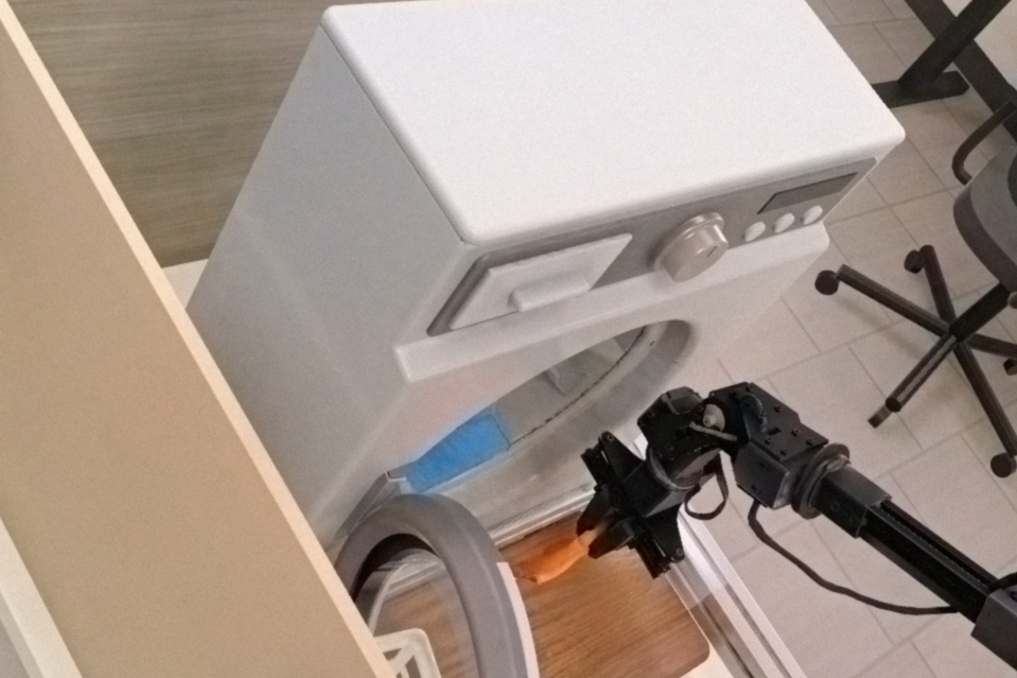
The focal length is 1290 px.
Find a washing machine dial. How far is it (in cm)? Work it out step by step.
Location: (695, 254)
Endpoints: (657, 271), (723, 227)
Size in the image = √((723 − 657)² + (271 − 227)²) = 79 px
Real size ≈ 4.6 cm
Depth = focal length × real size / size in the image = 1290 × 4.6 / 79 = 75.1 cm
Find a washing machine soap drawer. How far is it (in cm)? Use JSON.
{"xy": [540, 284], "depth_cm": 66.3}
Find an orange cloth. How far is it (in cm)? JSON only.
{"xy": [547, 570], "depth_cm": 87.4}
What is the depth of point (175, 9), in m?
0.891
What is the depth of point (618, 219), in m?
0.675
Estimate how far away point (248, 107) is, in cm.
103.6
